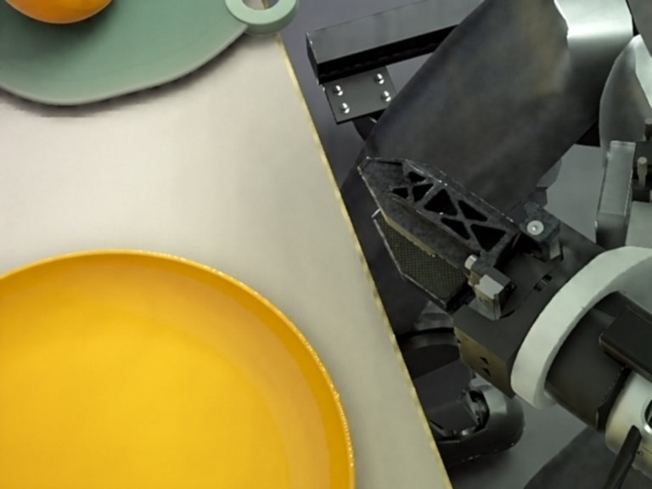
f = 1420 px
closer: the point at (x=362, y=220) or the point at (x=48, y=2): the point at (x=48, y=2)
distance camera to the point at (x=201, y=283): 0.566 meters
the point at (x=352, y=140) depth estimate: 1.538 meters
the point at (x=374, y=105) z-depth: 1.427 meters
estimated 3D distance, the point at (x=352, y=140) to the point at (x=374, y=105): 0.116 meters
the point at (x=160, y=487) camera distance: 0.542 meters
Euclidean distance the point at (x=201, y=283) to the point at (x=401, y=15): 0.903 meters
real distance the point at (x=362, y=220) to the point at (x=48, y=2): 0.309 meters
